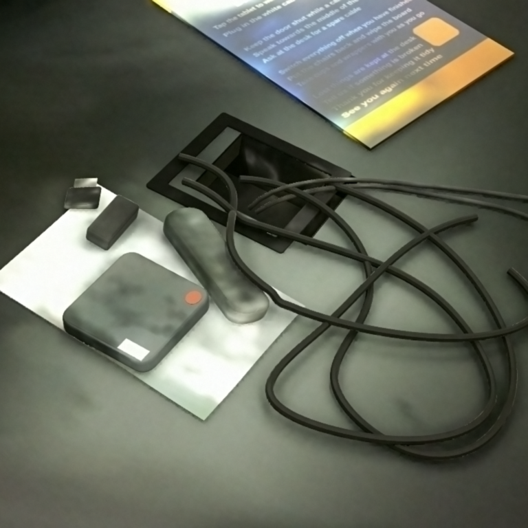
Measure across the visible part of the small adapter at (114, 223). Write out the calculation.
True size ~ 2.3 cm
Edges: (101, 212), (124, 232)
Size in the image = sqrt((124 - 101)**2 + (232 - 212)**2) = 30 px
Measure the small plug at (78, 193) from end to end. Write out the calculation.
True size ~ 2.6 cm
Edges: (66, 193), (101, 193)
Size in the image = 101 - 66 = 35 px
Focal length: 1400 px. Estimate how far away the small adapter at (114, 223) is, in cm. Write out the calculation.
Depth = focal length * true size / size in the image = 1400 * 2.3 / 30 = 107.3 cm
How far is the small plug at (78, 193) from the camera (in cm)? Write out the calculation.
Depth = focal length * true size / size in the image = 1400 * 2.6 / 35 = 104.0 cm
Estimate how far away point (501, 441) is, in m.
0.981
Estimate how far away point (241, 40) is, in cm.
124.8
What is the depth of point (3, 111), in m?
1.141
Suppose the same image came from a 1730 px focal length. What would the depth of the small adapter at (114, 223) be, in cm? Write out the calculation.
Depth = focal length * true size / size in the image = 1730 * 2.3 / 30 = 132.6 cm
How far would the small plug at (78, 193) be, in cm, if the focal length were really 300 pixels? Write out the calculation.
Depth = focal length * true size / size in the image = 300 * 2.6 / 35 = 22.3 cm
